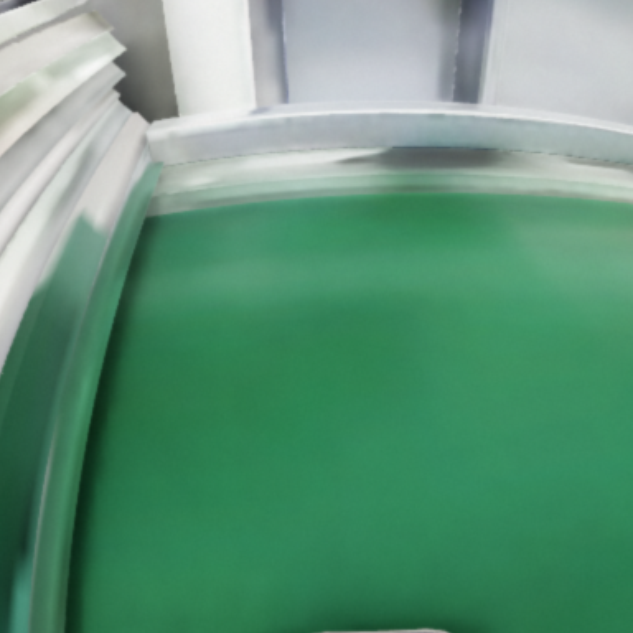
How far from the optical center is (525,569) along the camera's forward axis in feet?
0.328

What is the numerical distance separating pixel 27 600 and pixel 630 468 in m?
0.167

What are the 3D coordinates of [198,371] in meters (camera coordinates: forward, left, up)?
(0.157, 0.039, -0.018)

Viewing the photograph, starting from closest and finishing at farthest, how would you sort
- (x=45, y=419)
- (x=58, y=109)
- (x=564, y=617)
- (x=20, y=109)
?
(x=564, y=617), (x=45, y=419), (x=20, y=109), (x=58, y=109)

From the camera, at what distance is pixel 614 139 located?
270 millimetres

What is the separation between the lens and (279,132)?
263 mm

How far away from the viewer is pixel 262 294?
188 mm

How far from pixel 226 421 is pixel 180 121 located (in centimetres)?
20.1

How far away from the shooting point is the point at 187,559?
0.350 feet

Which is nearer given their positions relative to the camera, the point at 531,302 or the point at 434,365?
the point at 434,365

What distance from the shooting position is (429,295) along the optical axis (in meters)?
0.184

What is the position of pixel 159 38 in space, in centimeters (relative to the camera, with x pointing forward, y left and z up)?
(27.6, 10.4, 18.9)

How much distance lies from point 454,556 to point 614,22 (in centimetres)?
33.8

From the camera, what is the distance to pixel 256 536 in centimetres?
11.2

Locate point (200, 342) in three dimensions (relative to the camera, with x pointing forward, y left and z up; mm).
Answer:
(168, 41, -8)

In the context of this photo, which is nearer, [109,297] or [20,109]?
[20,109]

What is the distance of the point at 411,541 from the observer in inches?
4.28

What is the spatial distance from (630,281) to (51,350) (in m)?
0.236

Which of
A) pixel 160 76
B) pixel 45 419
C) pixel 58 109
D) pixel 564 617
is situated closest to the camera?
pixel 564 617

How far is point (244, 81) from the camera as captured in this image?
26.8 centimetres

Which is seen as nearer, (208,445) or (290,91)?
(208,445)

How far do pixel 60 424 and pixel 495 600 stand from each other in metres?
0.131

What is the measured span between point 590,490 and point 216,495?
106 mm
